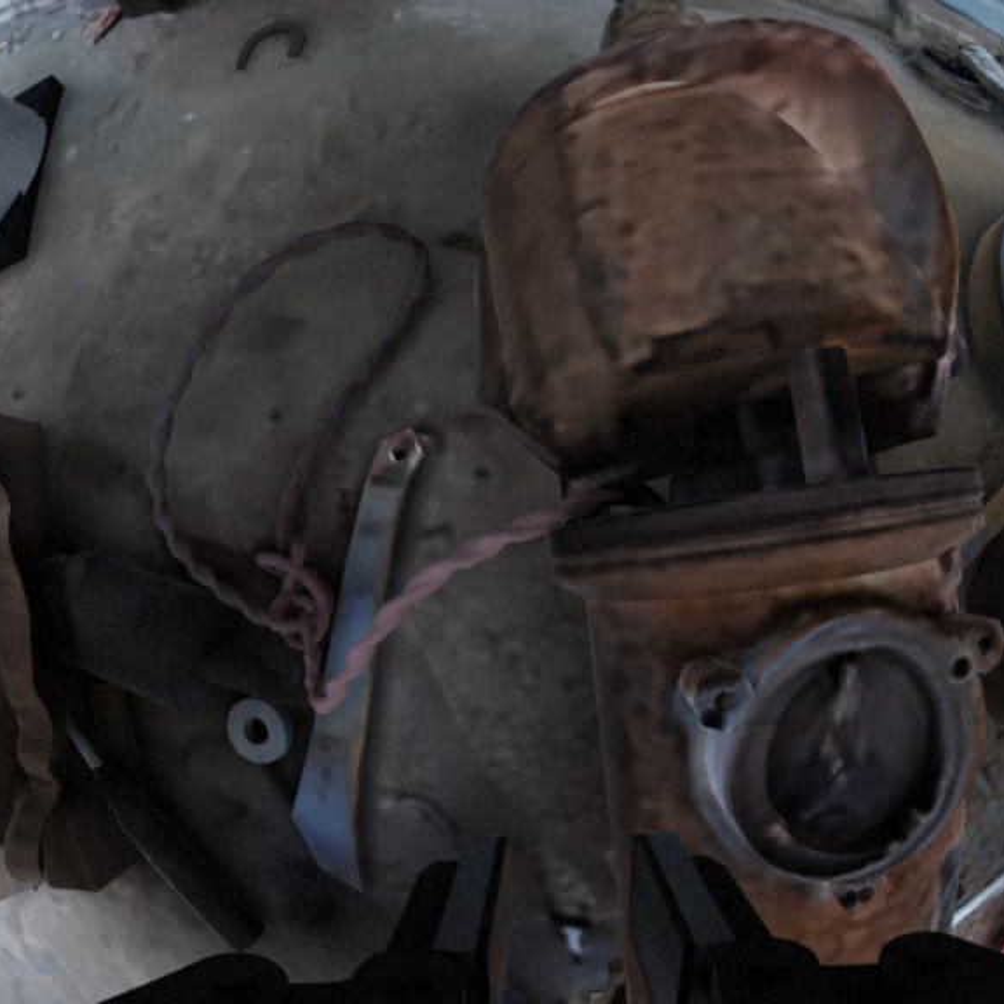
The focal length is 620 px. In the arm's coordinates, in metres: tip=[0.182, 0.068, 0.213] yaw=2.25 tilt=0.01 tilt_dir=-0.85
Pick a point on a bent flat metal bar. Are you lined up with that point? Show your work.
Bent flat metal bar: pixel (342, 738)
Going straight down, the gripper lands at: (557, 677)
Gap right in the picture ≈ -0.101 m
Gap up in the picture ≈ -0.030 m
Picture right, in the arm's axes = (cos(yaw), sin(yaw)) = (cos(2.25), sin(2.25)) = (-0.628, 0.778)
Picture up, in the arm's axes = (-sin(yaw), cos(yaw)) = (-0.778, -0.628)
Move = gap right · picture right + gap up · picture up = -0.101 · (-0.628, 0.778) + (-0.030) · (-0.778, -0.628) = (0.087, -0.060) m
Goal = tip + move = (0.182, 0.068) + (0.087, -0.060) = (0.269, 0.008) m
Length of the move = √(0.087² + (-0.060)²) = 0.106 m
Lined up (within 0.02 m)? 0.106 ≥ 0.02, so no
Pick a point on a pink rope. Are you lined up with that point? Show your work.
Pink rope: pixel (424, 581)
Going straight down, the gripper lands at: (557, 677)
Gap right in the picture ≈ -0.039 m
Gap up in the picture ≈ 0.051 m
Picture right, in the arm's axes = (cos(yaw), sin(yaw)) = (cos(2.25), sin(2.25)) = (-0.628, 0.778)
Picture up, in the arm's axes = (-sin(yaw), cos(yaw)) = (-0.778, -0.628)
Move = gap right · picture right + gap up · picture up = -0.039 · (-0.628, 0.778) + 0.051 · (-0.778, -0.628) = (-0.015, -0.062) m
Goal = tip + move = (0.182, 0.068) + (-0.015, -0.062) = (0.167, 0.006) m
Length of the move = √((-0.015)² + (-0.062)²) = 0.064 m
Lined up (within 0.02 m)? 0.064 ≥ 0.02, so no
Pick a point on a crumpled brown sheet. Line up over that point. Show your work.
Crumpled brown sheet: pixel (7, 757)
Going straight down, the gripper lands at: (557, 677)
Gap right in the picture ≈ -0.269 m
Gap up in the picture ≈ -0.049 m
Picture right, in the arm's axes = (cos(yaw), sin(yaw)) = (cos(2.25), sin(2.25)) = (-0.628, 0.778)
Picture up, in the arm's axes = (-sin(yaw), cos(yaw)) = (-0.778, -0.628)
Move = gap right · picture right + gap up · picture up = -0.269 · (-0.628, 0.778) + (-0.049) · (-0.778, -0.628) = (0.207, -0.179) m
Goal = tip + move = (0.182, 0.068) + (0.207, -0.179) = (0.389, -0.111) m
Length of the move = √(0.207² + (-0.179)²) = 0.274 m
Lined up before moving (within 0.02 m)? 0.274 ≥ 0.02, so no
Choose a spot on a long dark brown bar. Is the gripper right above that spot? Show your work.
Long dark brown bar: pixel (159, 841)
Going straight down, the gripper lands at: (557, 677)
Gap right in the picture ≈ -0.201 m
Gap up in the picture ≈ -0.093 m
Picture right, in the arm's axes = (cos(yaw), sin(yaw)) = (cos(2.25), sin(2.25)) = (-0.628, 0.778)
Picture up, in the arm's axes = (-sin(yaw), cos(yaw)) = (-0.778, -0.628)
Move = gap right · picture right + gap up · picture up = -0.201 · (-0.628, 0.778) + (-0.093) · (-0.778, -0.628) = (0.199, -0.098) m
Goal = tip + move = (0.182, 0.068) + (0.199, -0.098) = (0.381, -0.030) m
Length of the move = √(0.199² + (-0.098)²) = 0.222 m
Lined up (within 0.02 m)? 0.222 ≥ 0.02, so no
